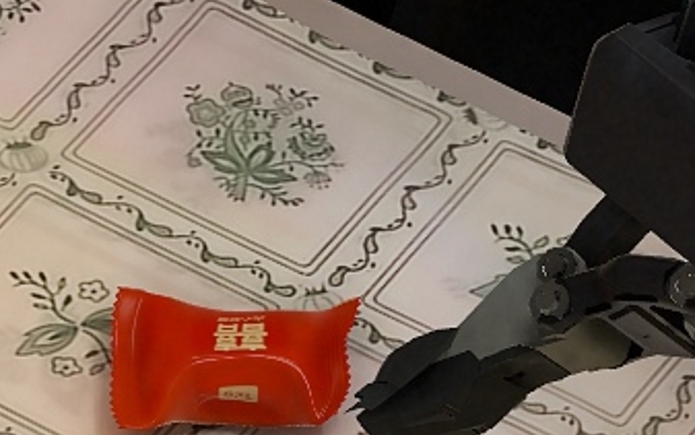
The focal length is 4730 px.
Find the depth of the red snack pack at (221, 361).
Roughly 125 cm

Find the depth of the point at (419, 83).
Roughly 136 cm

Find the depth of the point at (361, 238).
Roughly 132 cm

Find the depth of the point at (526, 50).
Roughly 189 cm

